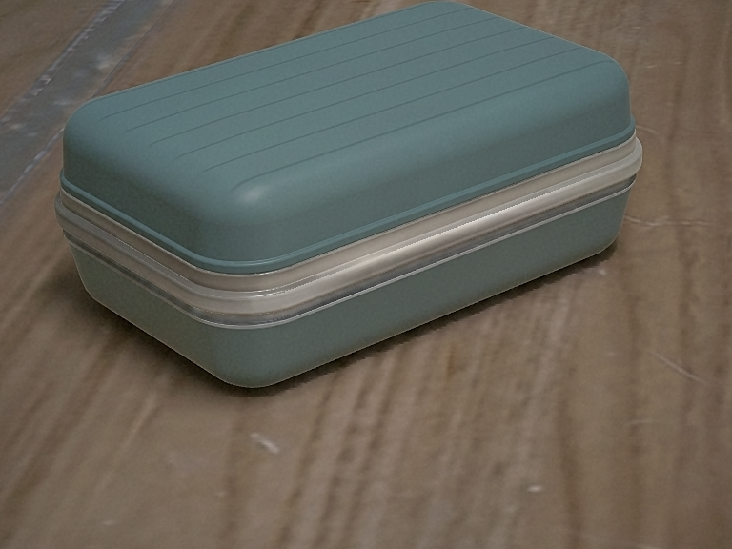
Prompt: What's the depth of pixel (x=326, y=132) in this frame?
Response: The camera is 42.5cm from pixel (x=326, y=132).

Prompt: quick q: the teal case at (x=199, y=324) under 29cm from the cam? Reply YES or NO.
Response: NO

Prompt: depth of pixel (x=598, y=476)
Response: Roughly 39.2cm from the viewpoint.

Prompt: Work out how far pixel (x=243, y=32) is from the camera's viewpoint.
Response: Roughly 62.6cm.

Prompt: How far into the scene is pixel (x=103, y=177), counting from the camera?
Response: Around 43.2cm.

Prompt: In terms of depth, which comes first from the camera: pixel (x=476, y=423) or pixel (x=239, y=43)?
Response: Going with pixel (x=476, y=423).

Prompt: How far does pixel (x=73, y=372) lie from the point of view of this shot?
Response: Around 43.6cm.

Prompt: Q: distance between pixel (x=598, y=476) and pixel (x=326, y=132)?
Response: Somewhere around 9.2cm.

